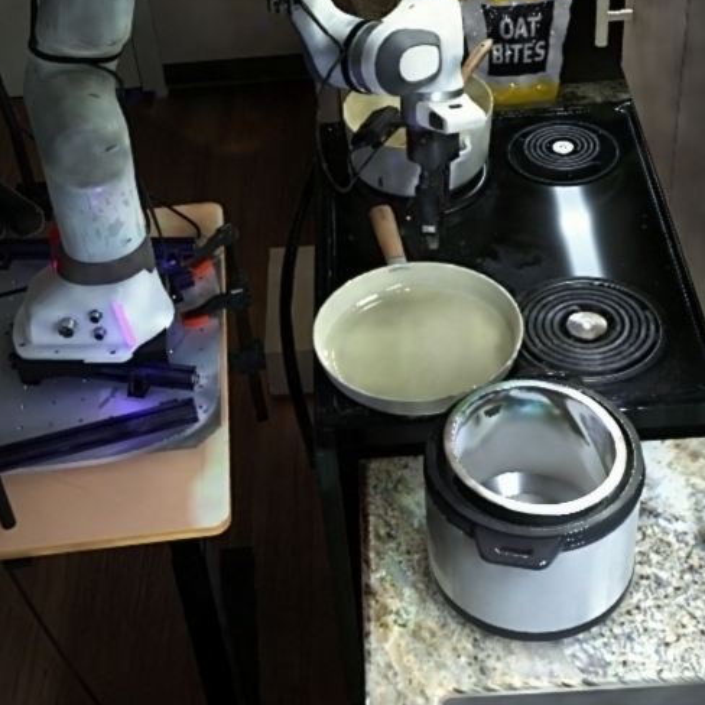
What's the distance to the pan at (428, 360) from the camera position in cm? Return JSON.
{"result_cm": 186}
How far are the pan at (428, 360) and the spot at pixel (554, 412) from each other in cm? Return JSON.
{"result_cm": 27}
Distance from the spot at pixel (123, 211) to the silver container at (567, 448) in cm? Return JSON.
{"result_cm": 63}
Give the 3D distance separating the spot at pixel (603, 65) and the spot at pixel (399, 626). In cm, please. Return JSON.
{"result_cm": 125}
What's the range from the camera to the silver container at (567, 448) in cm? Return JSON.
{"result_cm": 166}
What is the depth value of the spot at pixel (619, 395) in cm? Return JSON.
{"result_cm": 182}
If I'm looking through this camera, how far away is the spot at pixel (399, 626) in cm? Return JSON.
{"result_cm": 163}
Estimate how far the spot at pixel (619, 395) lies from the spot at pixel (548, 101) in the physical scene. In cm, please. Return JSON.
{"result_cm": 79}
